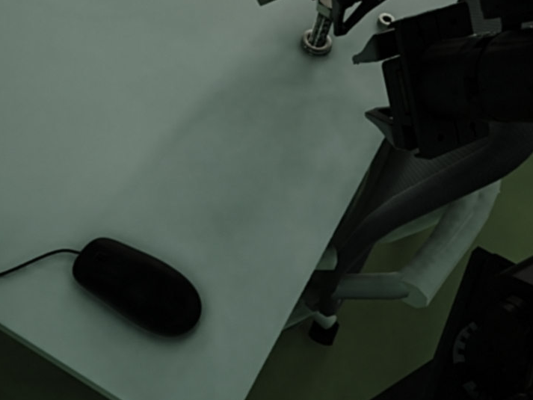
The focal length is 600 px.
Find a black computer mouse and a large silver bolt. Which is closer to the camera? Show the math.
Black computer mouse: at (134, 279), depth ≈ 46.9 cm
Large silver bolt: at (318, 35), depth ≈ 66.0 cm
Depths: 46.9 < 66.0
Answer: black computer mouse
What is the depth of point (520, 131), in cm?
45.4
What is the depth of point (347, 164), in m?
0.602
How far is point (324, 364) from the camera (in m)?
1.242
